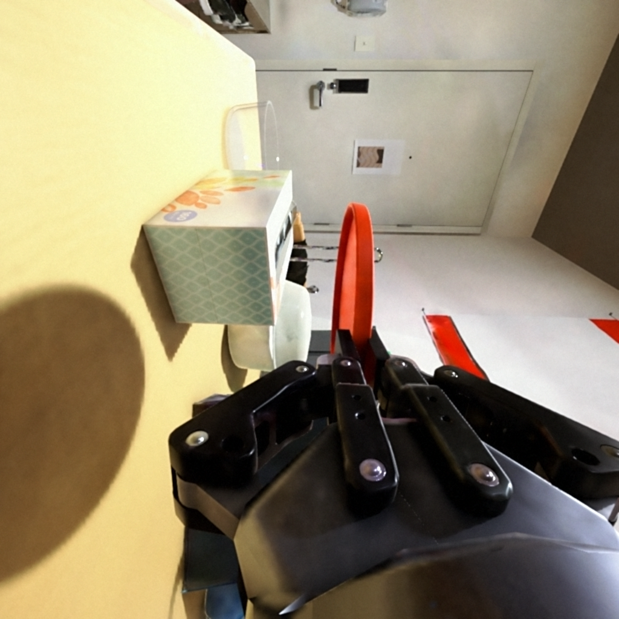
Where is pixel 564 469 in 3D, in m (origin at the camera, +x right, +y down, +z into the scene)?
(0.068, 0.042, 0.079)

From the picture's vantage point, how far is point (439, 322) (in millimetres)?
1363

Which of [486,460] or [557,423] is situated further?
[557,423]

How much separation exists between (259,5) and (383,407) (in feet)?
6.478

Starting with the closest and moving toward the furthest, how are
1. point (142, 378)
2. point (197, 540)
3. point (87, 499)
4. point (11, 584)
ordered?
1. point (11, 584)
2. point (87, 499)
3. point (142, 378)
4. point (197, 540)

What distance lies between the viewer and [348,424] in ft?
0.265

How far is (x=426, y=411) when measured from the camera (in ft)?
0.288

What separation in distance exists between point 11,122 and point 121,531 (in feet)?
1.042

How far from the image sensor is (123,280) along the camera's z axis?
25.7cm

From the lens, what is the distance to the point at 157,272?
310 mm

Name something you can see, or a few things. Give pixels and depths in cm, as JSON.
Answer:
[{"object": "clear bowl", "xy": [248, 152], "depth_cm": 49.2}, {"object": "tissue box", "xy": [222, 244], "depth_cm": 28.8}, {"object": "orange round disc", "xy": [357, 234], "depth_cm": 16.2}]

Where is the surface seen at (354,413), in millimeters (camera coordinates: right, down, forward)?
(13, 30, 86)

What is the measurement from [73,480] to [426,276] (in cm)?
180.5

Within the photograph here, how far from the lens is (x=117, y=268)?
0.250m

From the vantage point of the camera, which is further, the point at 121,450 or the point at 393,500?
the point at 121,450

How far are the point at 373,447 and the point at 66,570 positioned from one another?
0.893 ft

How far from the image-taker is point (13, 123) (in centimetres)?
16.3

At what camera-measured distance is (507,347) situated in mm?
1215
